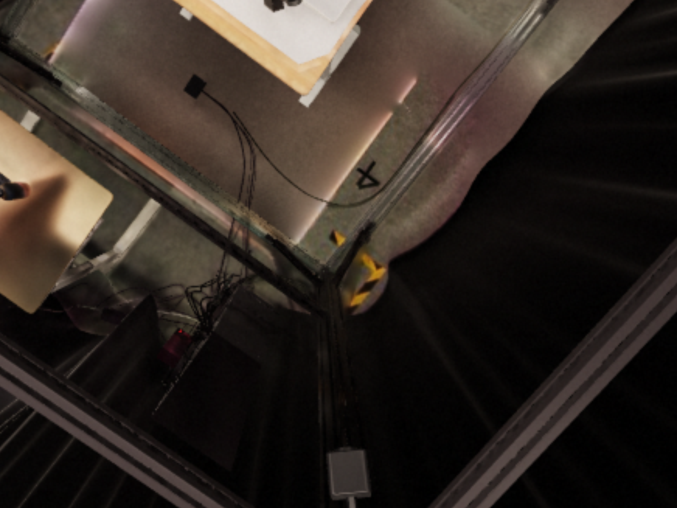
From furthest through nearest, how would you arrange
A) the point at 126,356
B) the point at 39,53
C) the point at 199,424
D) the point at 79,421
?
1. the point at 39,53
2. the point at 126,356
3. the point at 199,424
4. the point at 79,421

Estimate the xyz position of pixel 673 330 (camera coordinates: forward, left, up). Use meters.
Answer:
(1.166, -0.721, -0.164)

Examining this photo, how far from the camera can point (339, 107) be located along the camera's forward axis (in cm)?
250.8

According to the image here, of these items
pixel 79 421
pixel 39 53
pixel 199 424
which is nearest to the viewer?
pixel 79 421

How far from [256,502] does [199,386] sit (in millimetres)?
807

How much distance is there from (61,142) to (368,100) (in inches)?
63.44

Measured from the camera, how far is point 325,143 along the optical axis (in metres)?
2.54

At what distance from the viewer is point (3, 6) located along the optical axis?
7.611 feet

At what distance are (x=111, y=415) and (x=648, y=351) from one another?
1153 millimetres

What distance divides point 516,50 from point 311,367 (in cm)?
179.7

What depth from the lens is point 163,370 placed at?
8.582 ft

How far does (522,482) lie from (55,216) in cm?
176.0

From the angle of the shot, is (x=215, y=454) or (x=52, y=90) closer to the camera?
(x=215, y=454)

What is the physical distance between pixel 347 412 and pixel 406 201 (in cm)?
158.4

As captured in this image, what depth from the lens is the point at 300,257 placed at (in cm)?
263.1

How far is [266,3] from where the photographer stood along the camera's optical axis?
67.21 inches

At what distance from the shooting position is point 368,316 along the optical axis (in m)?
2.67

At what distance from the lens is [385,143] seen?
255.6cm

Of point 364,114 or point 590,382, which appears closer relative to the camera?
point 590,382

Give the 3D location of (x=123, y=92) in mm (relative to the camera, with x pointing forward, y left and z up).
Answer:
(2434, 1103, 828)

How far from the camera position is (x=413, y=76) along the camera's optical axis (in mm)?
2497

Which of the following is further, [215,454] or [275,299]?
[275,299]

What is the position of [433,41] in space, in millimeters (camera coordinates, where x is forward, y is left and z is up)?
(2469, -462, 1045)
